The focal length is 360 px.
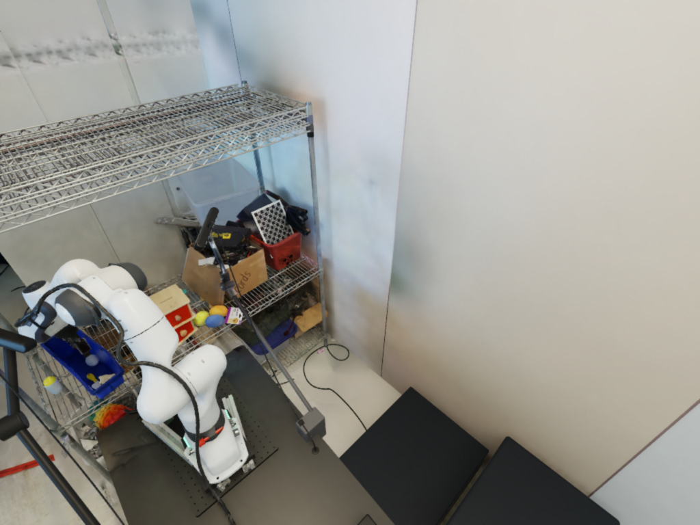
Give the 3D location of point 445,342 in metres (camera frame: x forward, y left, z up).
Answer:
(1.719, -0.454, -0.379)

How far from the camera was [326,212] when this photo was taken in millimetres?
1943

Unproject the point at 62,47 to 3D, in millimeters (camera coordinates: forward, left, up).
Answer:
(1739, 1383, 1035)

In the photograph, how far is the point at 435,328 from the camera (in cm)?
172.4

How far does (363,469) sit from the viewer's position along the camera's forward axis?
1.73 meters

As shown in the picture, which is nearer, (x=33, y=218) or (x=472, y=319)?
(x=472, y=319)

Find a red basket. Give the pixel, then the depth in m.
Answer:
(284, 248), 1.996 m

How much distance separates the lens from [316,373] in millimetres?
2371

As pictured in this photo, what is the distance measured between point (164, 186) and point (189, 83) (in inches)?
26.26

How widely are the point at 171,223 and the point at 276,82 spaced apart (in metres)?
1.14

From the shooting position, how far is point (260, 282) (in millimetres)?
1971

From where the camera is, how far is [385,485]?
1.68 meters

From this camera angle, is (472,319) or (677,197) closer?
(677,197)

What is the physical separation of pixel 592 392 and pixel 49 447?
2685 millimetres

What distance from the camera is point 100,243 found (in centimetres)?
225.9

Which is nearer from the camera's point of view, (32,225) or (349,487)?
(349,487)

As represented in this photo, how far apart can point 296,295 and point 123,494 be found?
4.330ft

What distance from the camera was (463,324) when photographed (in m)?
1.57
